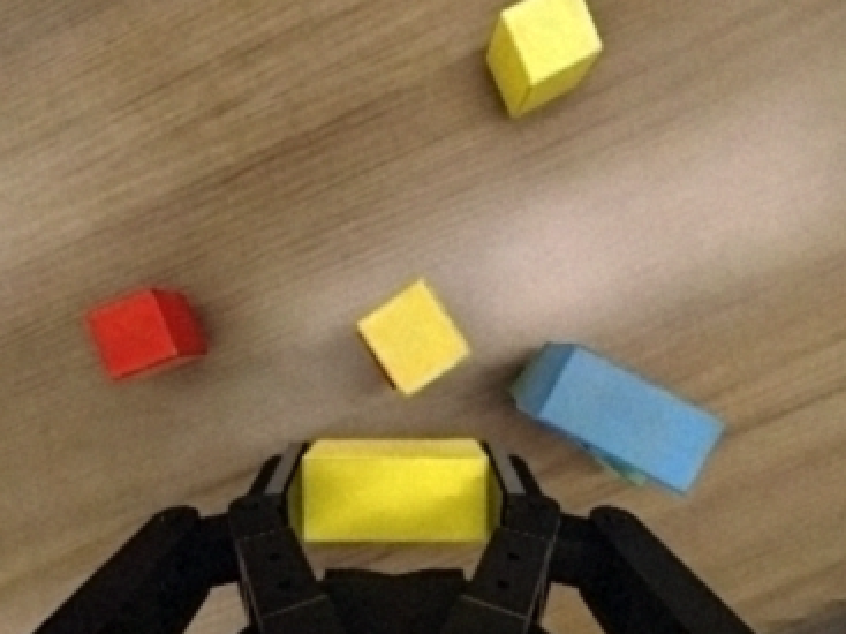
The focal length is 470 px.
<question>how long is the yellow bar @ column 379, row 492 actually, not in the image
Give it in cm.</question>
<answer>That's around 6.0 cm.</answer>
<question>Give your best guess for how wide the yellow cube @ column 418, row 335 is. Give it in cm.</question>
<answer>Best guess: 2.7 cm.</answer>
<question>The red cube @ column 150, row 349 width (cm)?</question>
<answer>Best guess: 4.0 cm.</answer>
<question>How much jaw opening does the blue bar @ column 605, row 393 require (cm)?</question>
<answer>Close to 2.8 cm.</answer>
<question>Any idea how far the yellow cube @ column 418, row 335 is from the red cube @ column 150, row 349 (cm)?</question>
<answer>It comes to 10.9 cm.</answer>
